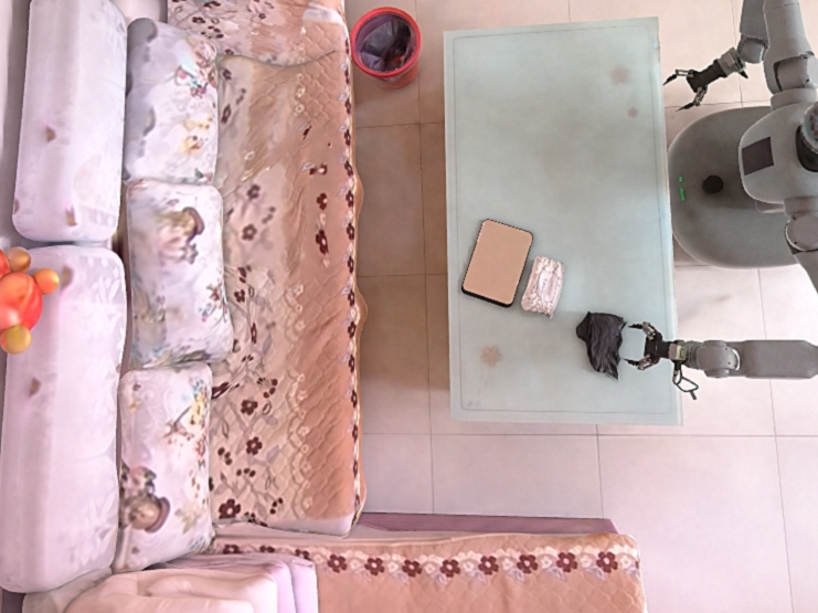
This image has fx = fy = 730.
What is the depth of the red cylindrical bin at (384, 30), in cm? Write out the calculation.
Real span ≈ 33.2 cm
Edge pixels: (385, 6), (385, 88)
Span in pixels = 88 - 6 = 82 px
Depth = focal length × real span / span in pixels = 730 × 33.2 / 82 = 295.6 cm
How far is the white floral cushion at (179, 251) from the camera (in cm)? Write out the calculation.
Real span ≈ 59.2 cm
Edge pixels: (178, 183), (181, 363)
Span in pixels = √((181 - 178)² + (363 - 183)²) = 180 px
Depth = focal length × real span / span in pixels = 730 × 59.2 / 180 = 240.1 cm
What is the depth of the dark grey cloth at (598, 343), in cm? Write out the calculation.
Real span ≈ 18.1 cm
Edge pixels: (595, 370), (603, 312)
Span in pixels = √((603 - 595)² + (370 - 312)²) = 59 px
Depth = focal length × real span / span in pixels = 730 × 18.1 / 59 = 223.9 cm
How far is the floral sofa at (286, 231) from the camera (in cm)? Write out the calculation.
Real span ≈ 157.7 cm
Edge pixels: (285, 531), (288, 66)
Span in pixels = √((288 - 285)² + (531 - 66)²) = 465 px
Depth = focal length × real span / span in pixels = 730 × 157.7 / 465 = 247.6 cm
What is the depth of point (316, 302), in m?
2.476
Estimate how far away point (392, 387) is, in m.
2.805
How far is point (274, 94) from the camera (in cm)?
259.6
